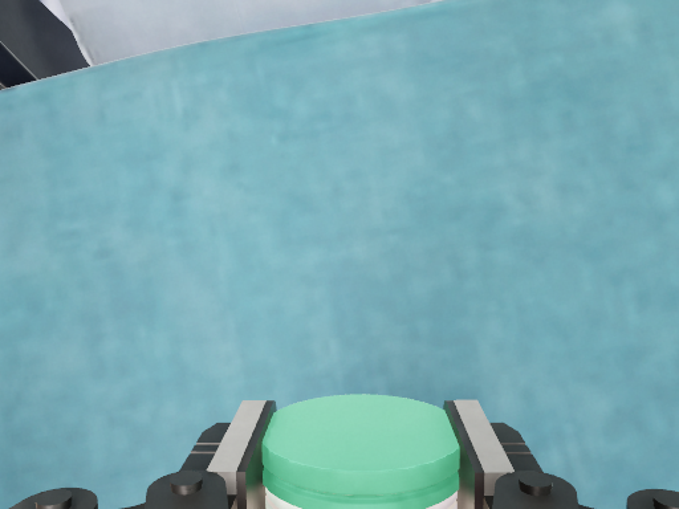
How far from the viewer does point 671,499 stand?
0.100 m

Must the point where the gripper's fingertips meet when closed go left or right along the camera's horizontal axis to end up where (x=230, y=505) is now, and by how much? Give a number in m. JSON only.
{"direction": "left", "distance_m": 0.022}

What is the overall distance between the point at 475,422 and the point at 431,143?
0.504 feet

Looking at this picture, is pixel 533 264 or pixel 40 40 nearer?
pixel 533 264

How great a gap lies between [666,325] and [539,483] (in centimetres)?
18.0

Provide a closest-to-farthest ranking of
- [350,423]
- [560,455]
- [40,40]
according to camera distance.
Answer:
1. [350,423]
2. [560,455]
3. [40,40]

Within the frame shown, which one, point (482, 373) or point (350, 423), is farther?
point (482, 373)

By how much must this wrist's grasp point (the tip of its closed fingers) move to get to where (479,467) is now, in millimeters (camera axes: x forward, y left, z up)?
(-31, -19, 7)

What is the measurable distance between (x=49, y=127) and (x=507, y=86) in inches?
7.06

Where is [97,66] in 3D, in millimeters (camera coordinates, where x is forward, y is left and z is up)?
(279, 96, 75)

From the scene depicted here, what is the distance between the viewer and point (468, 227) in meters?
0.266

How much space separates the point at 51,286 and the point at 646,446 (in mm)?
232

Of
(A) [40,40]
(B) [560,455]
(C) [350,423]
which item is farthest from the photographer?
(A) [40,40]

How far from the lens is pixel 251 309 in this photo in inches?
10.52

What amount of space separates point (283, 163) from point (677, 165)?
0.149 m

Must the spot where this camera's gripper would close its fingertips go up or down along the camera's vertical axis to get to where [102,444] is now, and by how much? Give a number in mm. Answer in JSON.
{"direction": "down", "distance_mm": 30}

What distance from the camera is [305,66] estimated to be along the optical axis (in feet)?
0.898

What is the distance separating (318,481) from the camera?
0.122 metres

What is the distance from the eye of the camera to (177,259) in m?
0.270

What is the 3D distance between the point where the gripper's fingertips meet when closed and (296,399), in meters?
0.119

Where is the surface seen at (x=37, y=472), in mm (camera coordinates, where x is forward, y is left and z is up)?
(266, 114, -83)

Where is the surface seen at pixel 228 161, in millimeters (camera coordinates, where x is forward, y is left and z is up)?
(272, 43, 36)

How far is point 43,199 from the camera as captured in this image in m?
0.274

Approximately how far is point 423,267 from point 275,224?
2.32 inches

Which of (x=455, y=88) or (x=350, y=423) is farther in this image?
(x=455, y=88)

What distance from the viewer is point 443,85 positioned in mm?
271

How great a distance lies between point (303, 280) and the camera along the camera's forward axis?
26.7cm
